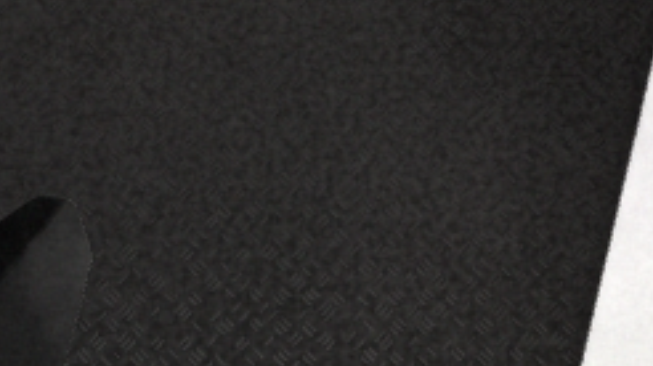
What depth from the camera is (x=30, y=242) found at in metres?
0.099

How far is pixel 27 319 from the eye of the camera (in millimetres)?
99

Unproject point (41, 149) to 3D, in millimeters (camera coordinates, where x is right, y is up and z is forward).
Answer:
(-118, 14, 388)

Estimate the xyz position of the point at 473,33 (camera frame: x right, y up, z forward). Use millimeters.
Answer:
(64, 65, 368)

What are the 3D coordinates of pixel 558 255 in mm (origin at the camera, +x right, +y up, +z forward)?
(96, -30, 349)

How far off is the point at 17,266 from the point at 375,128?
0.915 ft

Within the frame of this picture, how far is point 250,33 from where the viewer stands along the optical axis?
0.383m

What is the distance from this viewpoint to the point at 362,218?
36.4 cm

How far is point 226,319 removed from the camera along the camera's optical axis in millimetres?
366

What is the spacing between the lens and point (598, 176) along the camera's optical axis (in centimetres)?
35.1

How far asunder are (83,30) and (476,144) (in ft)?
0.581

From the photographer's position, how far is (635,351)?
332 mm

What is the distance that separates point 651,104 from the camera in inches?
13.58

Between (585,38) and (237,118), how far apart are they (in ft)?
0.502

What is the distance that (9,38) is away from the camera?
0.397 meters
